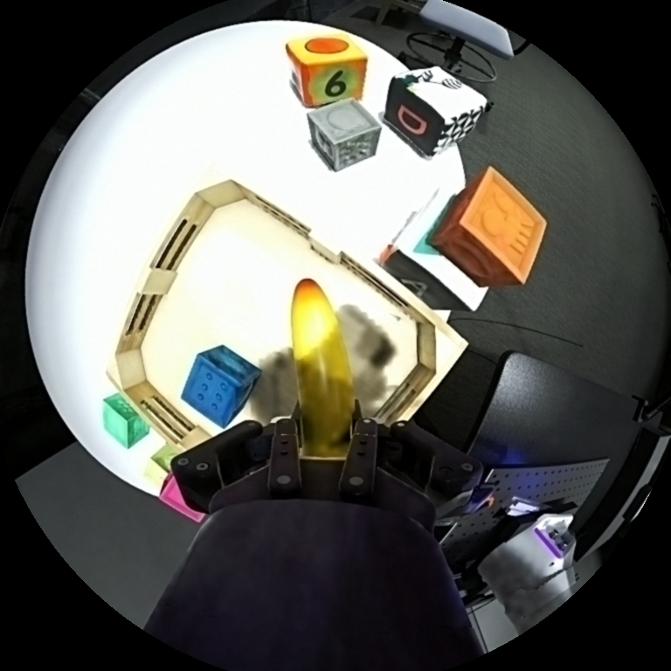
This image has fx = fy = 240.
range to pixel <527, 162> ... 85 cm
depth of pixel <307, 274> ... 24 cm
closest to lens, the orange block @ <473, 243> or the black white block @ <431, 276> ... The orange block
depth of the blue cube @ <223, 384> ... 20 cm
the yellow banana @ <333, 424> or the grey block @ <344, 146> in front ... The yellow banana
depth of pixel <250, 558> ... 3 cm
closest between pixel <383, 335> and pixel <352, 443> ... Pixel <352, 443>
